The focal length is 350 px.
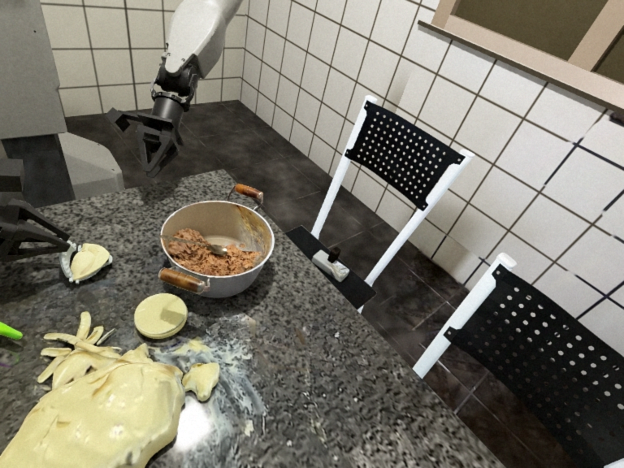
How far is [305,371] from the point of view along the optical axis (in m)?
0.551

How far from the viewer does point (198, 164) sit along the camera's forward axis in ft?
6.791

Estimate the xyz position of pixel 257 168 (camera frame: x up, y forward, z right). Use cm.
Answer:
(40.3, 217.7, -33.8)

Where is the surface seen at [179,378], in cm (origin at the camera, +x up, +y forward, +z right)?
(-19.8, 48.5, -18.2)

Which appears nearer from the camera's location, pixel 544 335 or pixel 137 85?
pixel 544 335

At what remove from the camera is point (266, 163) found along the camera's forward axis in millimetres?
2239

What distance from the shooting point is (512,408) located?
1378 millimetres

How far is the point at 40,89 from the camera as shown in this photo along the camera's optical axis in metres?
0.853

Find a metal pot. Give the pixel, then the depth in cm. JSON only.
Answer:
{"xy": [246, 231], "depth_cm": 69.8}

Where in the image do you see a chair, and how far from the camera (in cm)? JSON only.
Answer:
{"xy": [359, 292], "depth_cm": 110.6}

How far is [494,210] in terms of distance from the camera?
62.41 inches

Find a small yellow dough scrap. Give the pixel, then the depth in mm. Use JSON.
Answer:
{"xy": [200, 376], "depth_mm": 493}

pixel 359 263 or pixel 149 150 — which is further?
pixel 359 263

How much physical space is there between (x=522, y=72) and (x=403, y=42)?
22.02 inches

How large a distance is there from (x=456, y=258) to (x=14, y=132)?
5.861ft

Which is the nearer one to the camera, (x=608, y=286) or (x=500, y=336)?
(x=500, y=336)

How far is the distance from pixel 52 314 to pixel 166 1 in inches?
86.40

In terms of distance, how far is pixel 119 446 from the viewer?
0.396m

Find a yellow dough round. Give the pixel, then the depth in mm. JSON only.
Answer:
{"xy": [154, 317], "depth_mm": 541}

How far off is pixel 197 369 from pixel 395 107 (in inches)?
64.68

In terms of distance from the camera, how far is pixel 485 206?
5.281 ft
